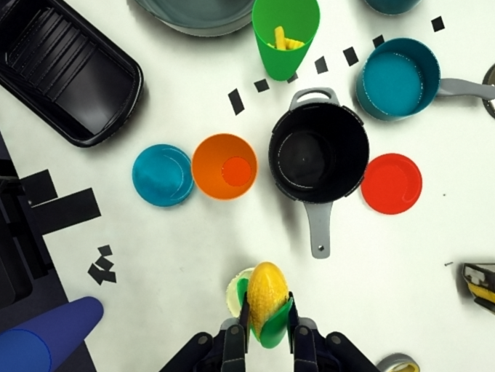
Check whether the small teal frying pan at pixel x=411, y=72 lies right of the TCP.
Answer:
yes
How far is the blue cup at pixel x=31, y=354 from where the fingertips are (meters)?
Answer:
About 0.36 m from the blue cup at pixel x=31, y=354.
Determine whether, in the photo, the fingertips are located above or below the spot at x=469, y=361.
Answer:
In the photo, the fingertips are above the spot at x=469, y=361.
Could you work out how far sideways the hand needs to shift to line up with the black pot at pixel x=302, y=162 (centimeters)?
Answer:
It's 5 cm to the right.
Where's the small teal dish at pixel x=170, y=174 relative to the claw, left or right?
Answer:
Left, as far as I can tell.
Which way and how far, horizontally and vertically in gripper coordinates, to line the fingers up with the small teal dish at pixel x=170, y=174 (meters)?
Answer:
The in-plane displacement from the gripper axis to the small teal dish at pixel x=170, y=174 amounts to 0.16 m to the left and 0.12 m up.
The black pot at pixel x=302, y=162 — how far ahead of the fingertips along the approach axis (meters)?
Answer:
About 0.12 m along the axis.
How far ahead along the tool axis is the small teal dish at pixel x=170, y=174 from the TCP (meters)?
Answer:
Something like 0.12 m.
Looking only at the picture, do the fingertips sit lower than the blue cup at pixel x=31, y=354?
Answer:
No.
